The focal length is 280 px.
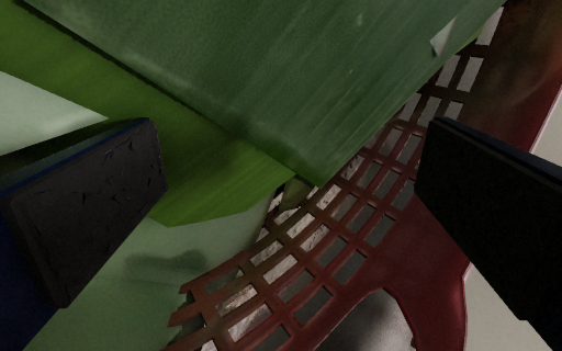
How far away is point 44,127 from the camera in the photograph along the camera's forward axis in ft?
0.24

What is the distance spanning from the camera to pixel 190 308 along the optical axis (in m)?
0.14

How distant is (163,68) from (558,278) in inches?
3.97

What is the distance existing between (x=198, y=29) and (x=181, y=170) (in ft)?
0.19

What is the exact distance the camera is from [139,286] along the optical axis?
0.13 metres

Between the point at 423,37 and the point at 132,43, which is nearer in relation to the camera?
the point at 132,43

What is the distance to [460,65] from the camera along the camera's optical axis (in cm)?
19.5

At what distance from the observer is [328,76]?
127mm

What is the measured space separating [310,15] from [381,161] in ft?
0.42

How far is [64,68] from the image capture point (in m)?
0.07

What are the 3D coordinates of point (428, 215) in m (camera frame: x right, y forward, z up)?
(0.093, 0.173, -0.025)

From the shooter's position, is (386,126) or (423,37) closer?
(423,37)

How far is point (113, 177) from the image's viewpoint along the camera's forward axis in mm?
68

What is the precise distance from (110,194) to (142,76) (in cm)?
3.8

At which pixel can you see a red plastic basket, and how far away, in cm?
(419, 255), 16.0 cm

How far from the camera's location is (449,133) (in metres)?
0.07

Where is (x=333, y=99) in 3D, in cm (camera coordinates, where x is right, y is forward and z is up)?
(2.7, 14.0, 3.9)

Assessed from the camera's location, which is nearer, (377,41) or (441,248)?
(377,41)
